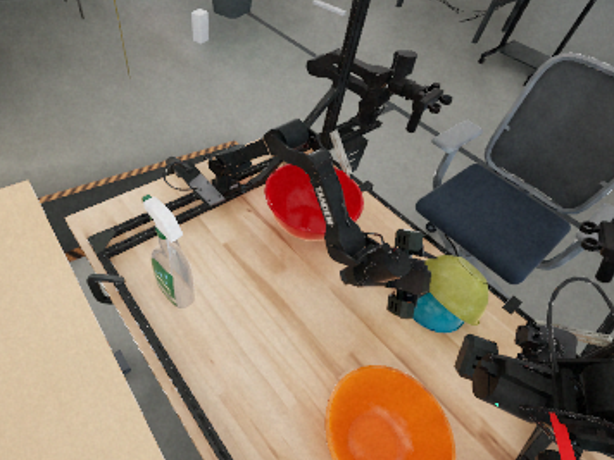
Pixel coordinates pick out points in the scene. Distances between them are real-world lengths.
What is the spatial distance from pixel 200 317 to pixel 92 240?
1.097 feet

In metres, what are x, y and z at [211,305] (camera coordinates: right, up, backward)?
(-0.222, -0.172, -0.846)

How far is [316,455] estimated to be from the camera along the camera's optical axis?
2.314 ft

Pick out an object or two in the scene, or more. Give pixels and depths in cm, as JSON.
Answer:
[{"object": "orange bowl", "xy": [383, 447], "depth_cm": 73.3}, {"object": "chair", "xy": [557, 150], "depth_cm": 165.1}, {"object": "clear spray bottle", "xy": [176, 276], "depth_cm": 72.0}, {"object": "green bowl", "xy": [449, 276], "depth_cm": 85.3}]

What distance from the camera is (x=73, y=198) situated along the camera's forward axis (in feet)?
6.566

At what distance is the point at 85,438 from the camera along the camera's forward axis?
0.608 meters

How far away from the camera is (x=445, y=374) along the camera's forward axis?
85.2cm

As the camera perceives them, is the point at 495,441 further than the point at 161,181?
No

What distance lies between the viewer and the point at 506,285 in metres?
2.187

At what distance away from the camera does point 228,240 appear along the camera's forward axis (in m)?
0.969

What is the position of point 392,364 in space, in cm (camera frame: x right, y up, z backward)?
(17.8, -28.8, -84.3)

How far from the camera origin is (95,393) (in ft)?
2.137

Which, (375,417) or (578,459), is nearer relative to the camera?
(578,459)

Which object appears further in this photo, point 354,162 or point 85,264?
point 85,264

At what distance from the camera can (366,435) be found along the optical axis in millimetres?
740

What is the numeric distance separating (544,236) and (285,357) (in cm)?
133.8

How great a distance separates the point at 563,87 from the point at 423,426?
1473 mm

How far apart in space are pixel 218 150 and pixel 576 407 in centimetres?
232.1
